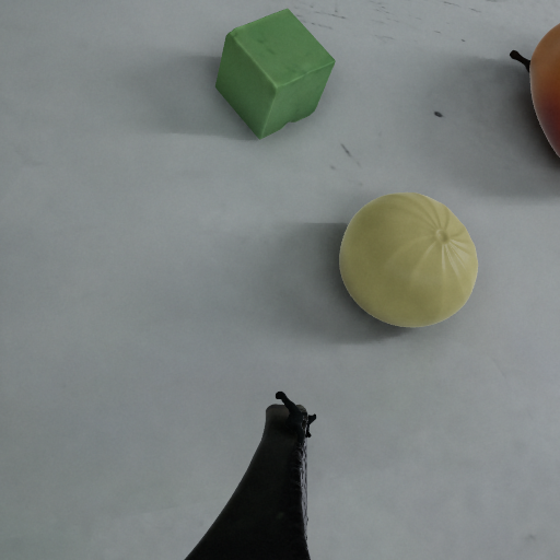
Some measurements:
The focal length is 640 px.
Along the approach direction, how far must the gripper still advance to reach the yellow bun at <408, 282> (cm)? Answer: 11.9cm
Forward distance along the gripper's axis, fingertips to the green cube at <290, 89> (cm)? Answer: 17.8cm
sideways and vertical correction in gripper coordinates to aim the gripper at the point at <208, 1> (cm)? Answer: Left by 7.3cm and up by 8.3cm
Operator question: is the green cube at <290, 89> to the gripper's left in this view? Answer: Yes
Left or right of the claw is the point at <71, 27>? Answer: Left
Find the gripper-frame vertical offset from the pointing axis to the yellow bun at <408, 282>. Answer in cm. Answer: Down by 1.7cm
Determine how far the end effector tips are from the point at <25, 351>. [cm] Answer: 16.5cm
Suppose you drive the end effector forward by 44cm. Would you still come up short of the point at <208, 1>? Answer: No
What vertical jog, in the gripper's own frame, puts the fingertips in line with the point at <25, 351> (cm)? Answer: Down by 3.3cm
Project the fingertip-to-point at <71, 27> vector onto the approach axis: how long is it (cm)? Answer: 21.3cm
